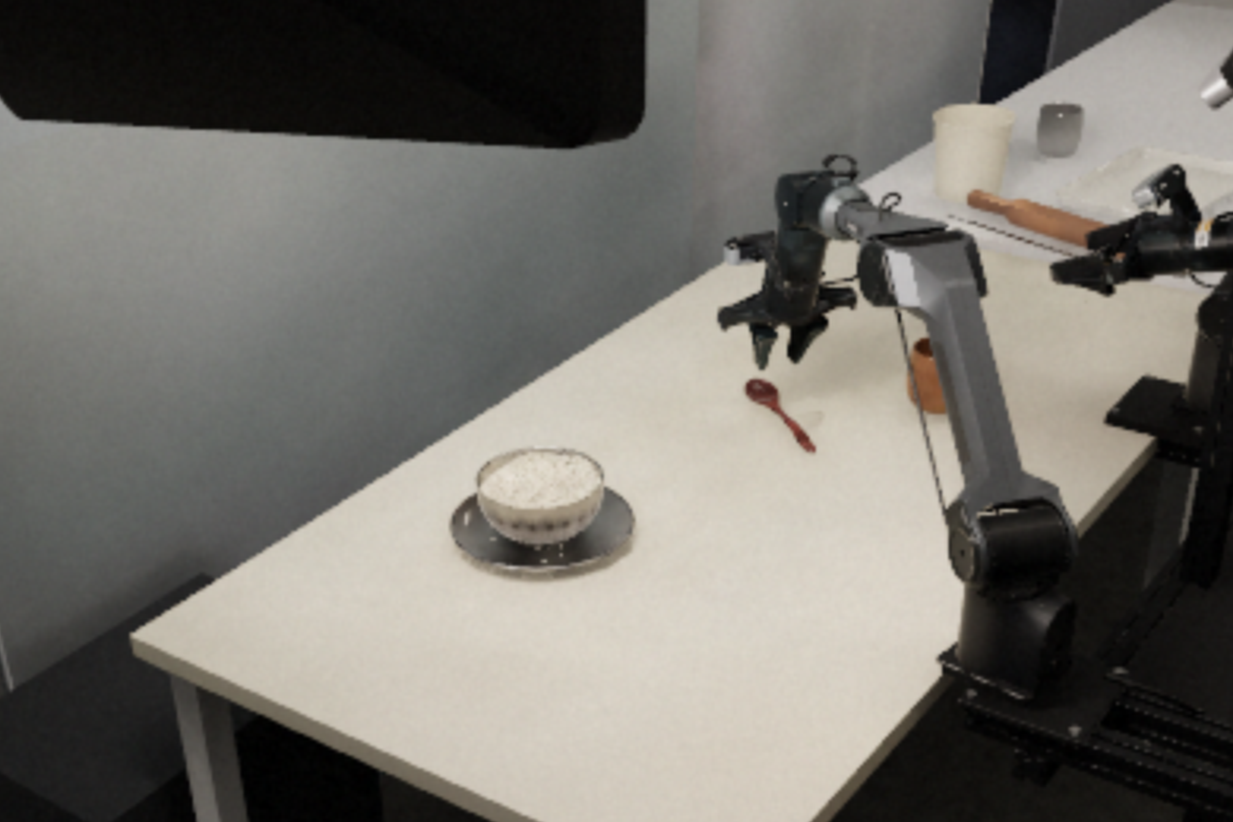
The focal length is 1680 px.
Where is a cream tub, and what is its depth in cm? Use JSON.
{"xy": [965, 137], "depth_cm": 249.0}
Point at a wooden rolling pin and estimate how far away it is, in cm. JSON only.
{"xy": [1054, 226], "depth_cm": 237.9}
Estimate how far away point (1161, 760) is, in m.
1.442
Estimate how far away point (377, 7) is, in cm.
82.8
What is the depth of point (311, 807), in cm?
204.8
